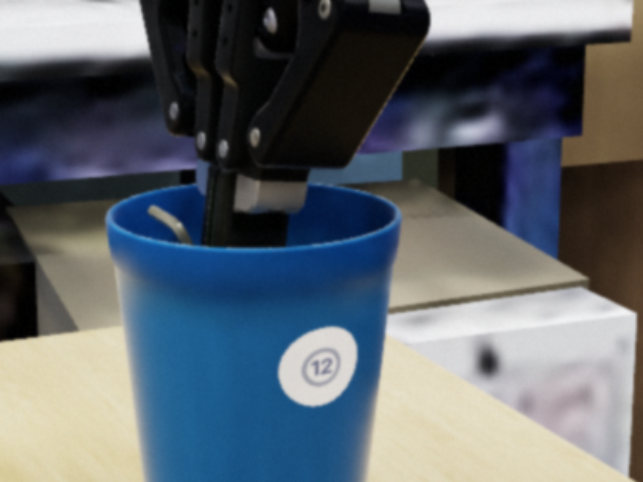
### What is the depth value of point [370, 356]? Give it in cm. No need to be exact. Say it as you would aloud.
Forty-seven centimetres

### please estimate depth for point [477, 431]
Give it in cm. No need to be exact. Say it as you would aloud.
Sixty-four centimetres

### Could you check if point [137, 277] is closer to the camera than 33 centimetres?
No

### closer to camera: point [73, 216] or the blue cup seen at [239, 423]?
The blue cup seen at [239, 423]

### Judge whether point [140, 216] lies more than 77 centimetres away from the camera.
No

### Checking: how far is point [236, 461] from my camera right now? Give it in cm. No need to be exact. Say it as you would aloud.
Forty-six centimetres

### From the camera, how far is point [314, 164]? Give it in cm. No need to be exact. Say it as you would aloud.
Forty-five centimetres

